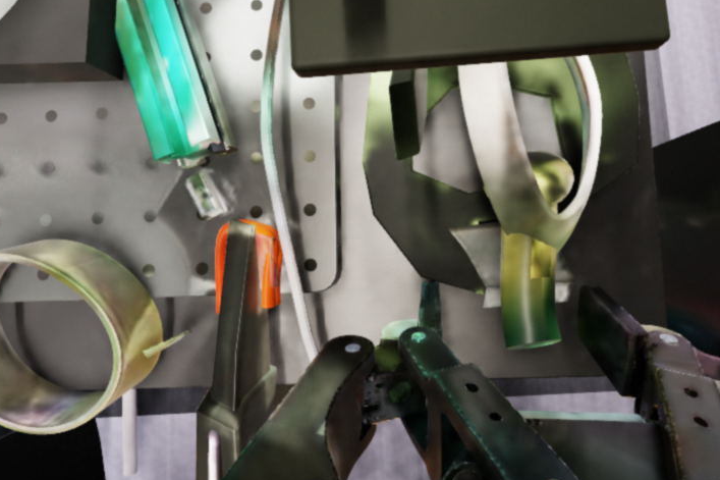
(1) Give the horizontal offset in the image from the fingertips to point (72, 132).
[1] right 8.0 inches
[2] left 8.0 inches
Solution: [2] left 8.0 inches
(2) fingertips to point (72, 132), forward component along the approach axis only?
[1] 0.8 inches
[2] 1.5 inches
Solution: [2] 1.5 inches
